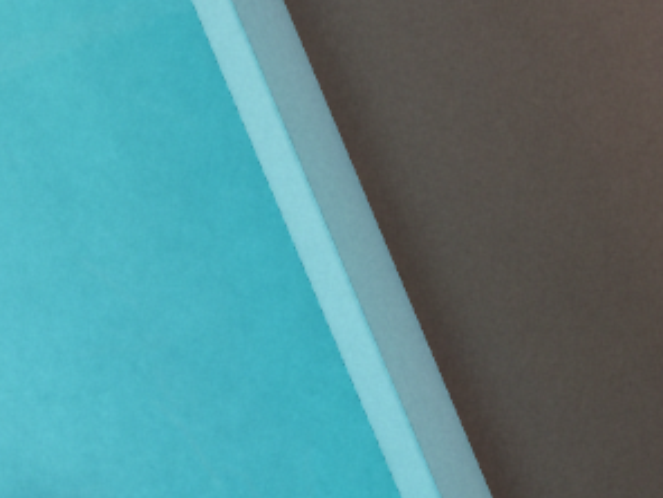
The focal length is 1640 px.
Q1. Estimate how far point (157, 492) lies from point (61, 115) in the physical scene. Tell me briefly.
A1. 7.3 cm

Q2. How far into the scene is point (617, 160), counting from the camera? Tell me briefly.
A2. Somewhere near 29.2 cm.

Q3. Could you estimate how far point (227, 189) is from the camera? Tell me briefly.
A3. Point (227, 189) sits about 29.6 cm away.

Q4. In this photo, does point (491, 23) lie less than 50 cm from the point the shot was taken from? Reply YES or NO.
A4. YES

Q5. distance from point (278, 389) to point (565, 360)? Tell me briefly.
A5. ~5.2 cm

